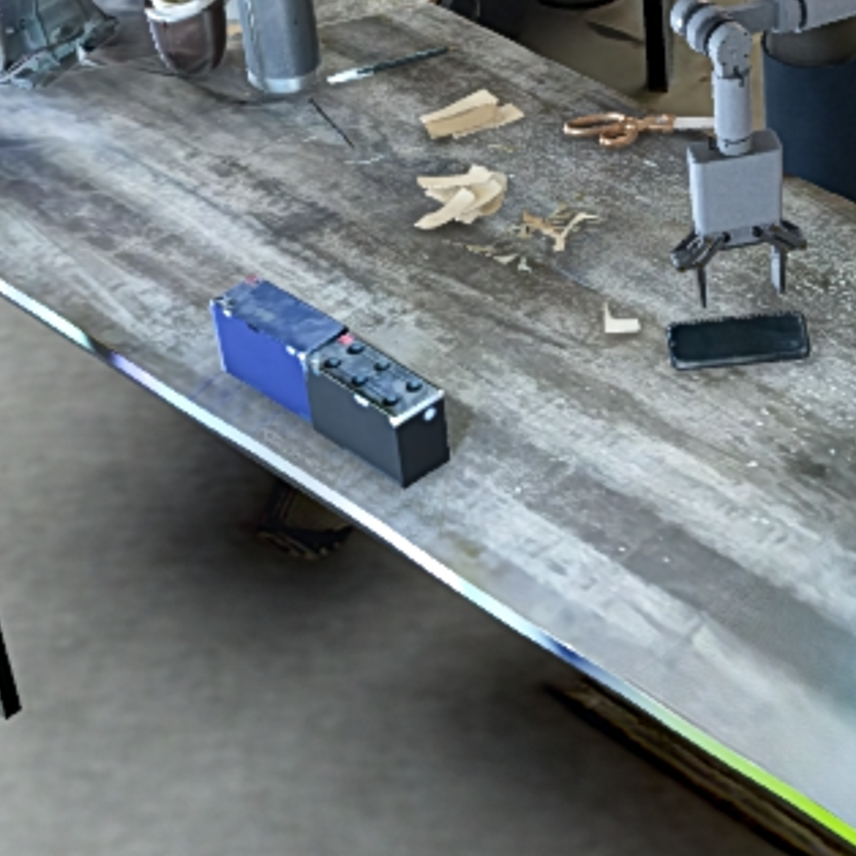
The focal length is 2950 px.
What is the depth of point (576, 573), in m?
2.999
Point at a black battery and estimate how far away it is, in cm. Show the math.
Position in the image: (410, 437)
Edges: (303, 360), (452, 459)
Apparent span = √((452 - 303)² + (459 - 360)²) = 179 px
Real span ≈ 19.1 cm
Depth = focal length · real span / apparent span = 2950 · 19.1 / 179 = 314.8 cm
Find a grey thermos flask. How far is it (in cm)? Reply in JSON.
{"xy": [284, 66], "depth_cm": 373.5}
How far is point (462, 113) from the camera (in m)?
3.676
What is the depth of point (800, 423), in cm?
316.3
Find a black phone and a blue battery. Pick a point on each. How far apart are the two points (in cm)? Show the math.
Black phone: pixel (701, 344), depth ≈ 326.8 cm
Blue battery: pixel (260, 353), depth ≈ 322.6 cm
Offset in the image plane ≈ 48.6 cm
Depth offset = 326.8 - 322.6 = 4.2 cm
Total distance = √(offset in the image plane² + depth offset²) = √(48.6² + 4.2²) = 48.8 cm
